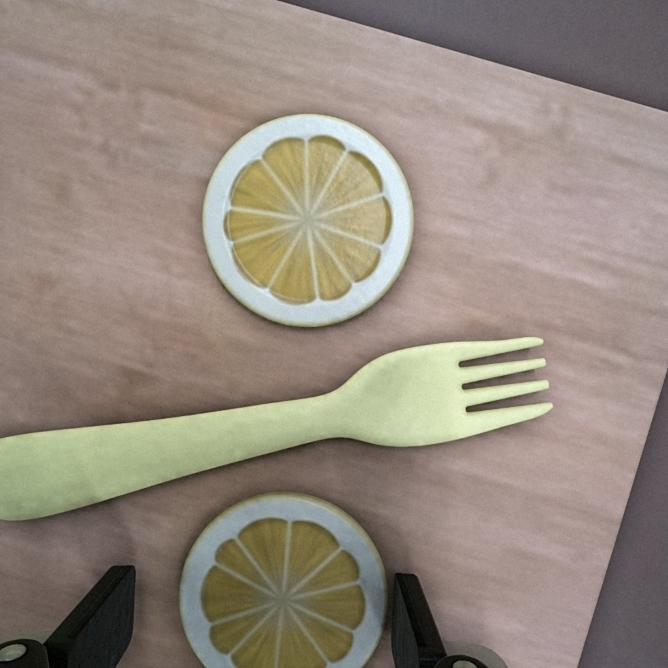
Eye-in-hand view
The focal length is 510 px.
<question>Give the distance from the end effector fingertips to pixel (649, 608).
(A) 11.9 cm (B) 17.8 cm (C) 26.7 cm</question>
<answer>A</answer>
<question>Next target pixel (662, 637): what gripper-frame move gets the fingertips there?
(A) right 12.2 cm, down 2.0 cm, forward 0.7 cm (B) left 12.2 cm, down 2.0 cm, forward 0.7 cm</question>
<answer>A</answer>
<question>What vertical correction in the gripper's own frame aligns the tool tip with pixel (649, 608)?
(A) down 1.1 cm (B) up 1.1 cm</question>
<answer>A</answer>
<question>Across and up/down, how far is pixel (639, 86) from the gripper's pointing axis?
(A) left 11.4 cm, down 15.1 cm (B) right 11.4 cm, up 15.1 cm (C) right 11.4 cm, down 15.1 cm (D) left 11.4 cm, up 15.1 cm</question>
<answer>B</answer>
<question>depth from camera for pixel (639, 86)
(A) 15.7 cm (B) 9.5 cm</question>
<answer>A</answer>
